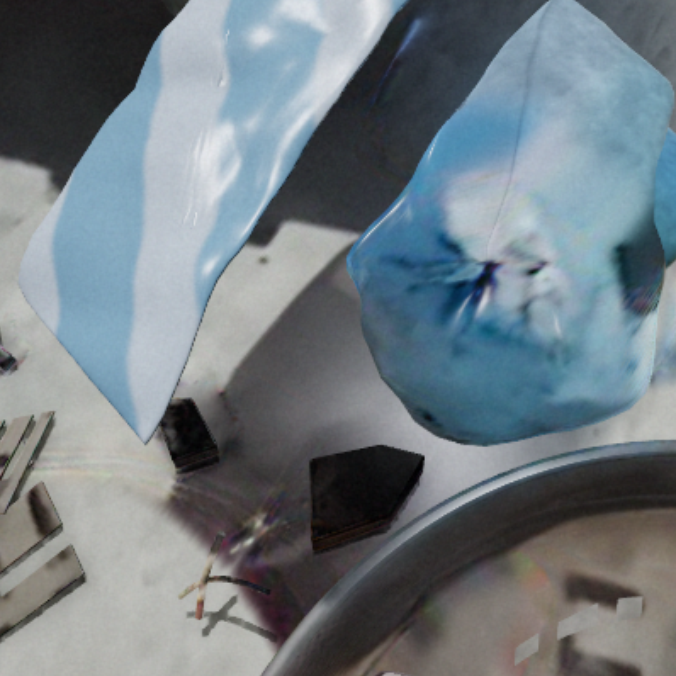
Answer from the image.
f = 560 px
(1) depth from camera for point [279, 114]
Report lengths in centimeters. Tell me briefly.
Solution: Roughly 11.4 centimeters.
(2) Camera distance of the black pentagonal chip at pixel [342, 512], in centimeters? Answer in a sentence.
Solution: The camera is 15.5 centimeters from the black pentagonal chip at pixel [342, 512].
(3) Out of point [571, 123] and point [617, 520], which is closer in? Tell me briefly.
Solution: Point [617, 520].
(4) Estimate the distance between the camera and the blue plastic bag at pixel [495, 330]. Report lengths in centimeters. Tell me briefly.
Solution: 14.5 centimeters, roughly.
